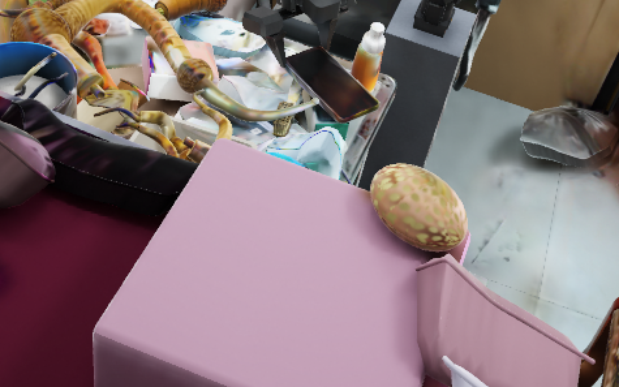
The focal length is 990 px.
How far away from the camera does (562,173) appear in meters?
2.55

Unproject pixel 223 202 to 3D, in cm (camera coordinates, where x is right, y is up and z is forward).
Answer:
(-8.4, -0.9, 96.5)

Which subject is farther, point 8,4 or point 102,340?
point 8,4

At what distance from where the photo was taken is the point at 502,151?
2.57 metres

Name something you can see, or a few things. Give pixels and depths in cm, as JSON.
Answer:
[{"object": "large yellow brown pipe", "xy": [56, 24], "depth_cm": 150.3}]

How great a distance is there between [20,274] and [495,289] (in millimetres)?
1446

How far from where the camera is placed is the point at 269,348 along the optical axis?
860mm

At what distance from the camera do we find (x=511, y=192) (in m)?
2.48

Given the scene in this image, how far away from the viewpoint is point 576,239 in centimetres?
240.3

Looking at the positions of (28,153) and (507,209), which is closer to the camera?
(28,153)

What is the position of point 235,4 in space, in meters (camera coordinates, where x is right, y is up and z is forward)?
(-0.199, 0.505, 2.634)

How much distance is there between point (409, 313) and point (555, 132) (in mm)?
1632

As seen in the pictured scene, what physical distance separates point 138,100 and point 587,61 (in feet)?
4.73

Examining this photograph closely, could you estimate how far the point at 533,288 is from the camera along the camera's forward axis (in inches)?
89.70

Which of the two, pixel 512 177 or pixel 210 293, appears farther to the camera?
pixel 512 177

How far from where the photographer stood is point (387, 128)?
1920mm

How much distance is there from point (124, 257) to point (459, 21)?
98.4cm

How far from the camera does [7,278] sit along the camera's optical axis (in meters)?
1.01
